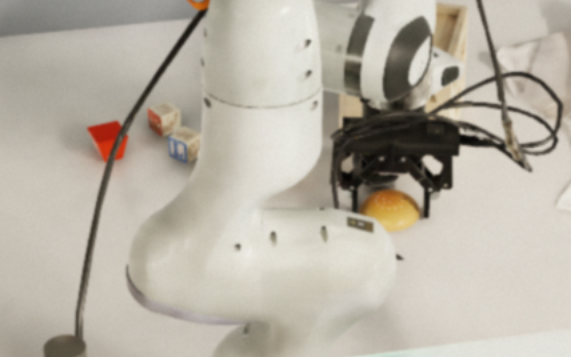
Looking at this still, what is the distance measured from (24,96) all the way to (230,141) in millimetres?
902

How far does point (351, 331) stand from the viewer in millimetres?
2322

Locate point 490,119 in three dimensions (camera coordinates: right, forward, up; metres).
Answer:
(0.266, 2.679, 0.077)

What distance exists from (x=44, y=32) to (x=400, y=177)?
1.932 ft

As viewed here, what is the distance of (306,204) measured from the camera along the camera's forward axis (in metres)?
2.525

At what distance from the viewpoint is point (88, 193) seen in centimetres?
254.6

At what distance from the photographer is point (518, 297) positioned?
2.370 meters

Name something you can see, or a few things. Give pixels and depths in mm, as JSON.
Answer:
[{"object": "yellow dome toy", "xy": [395, 212], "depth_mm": 2480}]

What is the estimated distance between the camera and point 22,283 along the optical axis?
239.9cm

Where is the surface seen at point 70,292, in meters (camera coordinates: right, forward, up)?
(-0.247, 2.384, -0.131)

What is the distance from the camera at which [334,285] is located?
1940 millimetres

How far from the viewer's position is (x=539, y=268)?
241.6 cm

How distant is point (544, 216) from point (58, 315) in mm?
602

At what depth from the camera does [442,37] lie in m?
2.594
